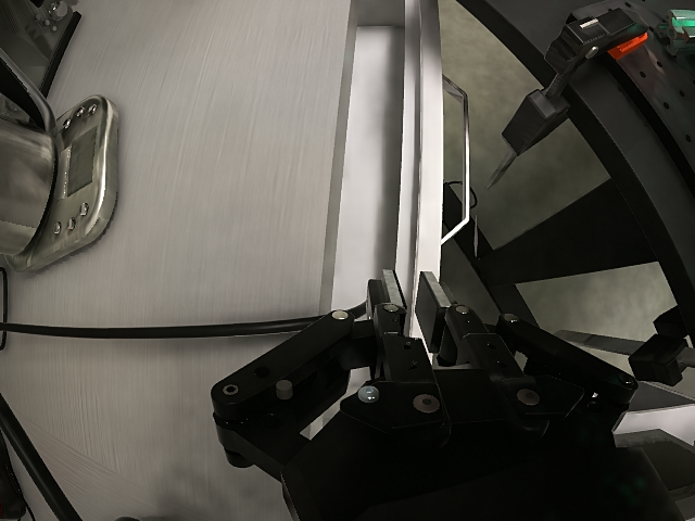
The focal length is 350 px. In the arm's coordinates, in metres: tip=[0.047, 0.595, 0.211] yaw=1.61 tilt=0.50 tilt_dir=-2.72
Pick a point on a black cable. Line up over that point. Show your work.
Black cable: at (213, 329)
Spot straight below the gripper: (406, 292)
Gap right in the image: about -0.115 m
Gap up in the image: about -0.030 m
Image right, in the arm's axes = (cos(yaw), sin(yaw)) = (cos(1.61), sin(1.61)) = (-0.039, 0.999)
Image up, in the arm's axes = (-sin(yaw), cos(yaw)) = (-0.999, -0.039)
Move = gap right * image right + gap up * image up = -0.115 * (-0.039, 0.999) + (-0.030) * (-0.999, -0.039) = (0.034, -0.114) m
Goal = tip + move = (0.047, 0.595) + (0.034, -0.114) = (0.081, 0.481) m
Length of the move = sqrt(0.034^2 + (-0.114)^2) = 0.119 m
Lined up before moving (within 0.02 m)? 0.119 >= 0.02, so no
